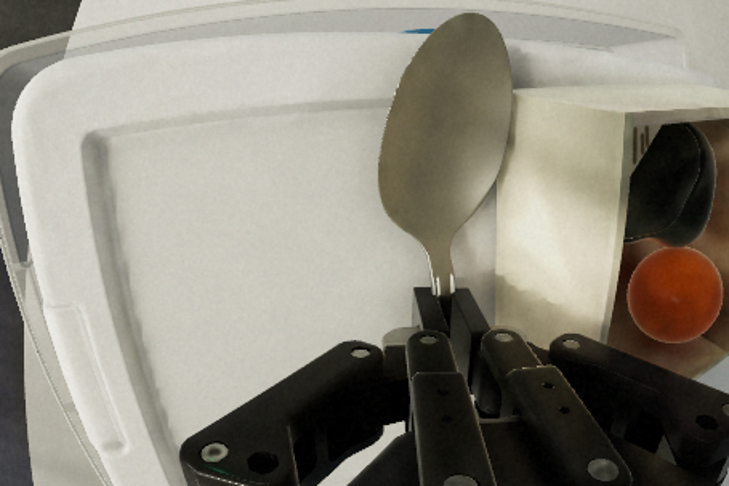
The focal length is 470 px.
The left-right offset of the toy orange near <688, 302> with respect to the end effector is 11.9 cm right.
For the fingertips to be even with the toy orange near <688, 302>, the arm must advance 0.6 cm.
